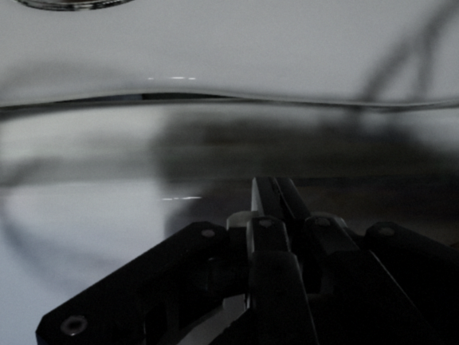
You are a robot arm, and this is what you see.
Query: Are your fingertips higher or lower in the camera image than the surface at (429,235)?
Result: Higher
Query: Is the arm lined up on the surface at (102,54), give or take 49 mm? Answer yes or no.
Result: No
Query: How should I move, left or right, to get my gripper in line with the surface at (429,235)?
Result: Right
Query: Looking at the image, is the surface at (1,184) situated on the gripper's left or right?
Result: Left
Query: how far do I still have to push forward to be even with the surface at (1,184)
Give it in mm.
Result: 83 mm
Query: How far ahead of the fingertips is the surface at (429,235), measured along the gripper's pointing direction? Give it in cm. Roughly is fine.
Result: 7 cm
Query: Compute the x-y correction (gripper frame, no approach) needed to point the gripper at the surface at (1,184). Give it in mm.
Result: 152 mm to the left, then 28 mm down
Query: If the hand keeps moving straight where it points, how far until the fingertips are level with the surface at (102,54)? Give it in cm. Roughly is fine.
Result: 10 cm
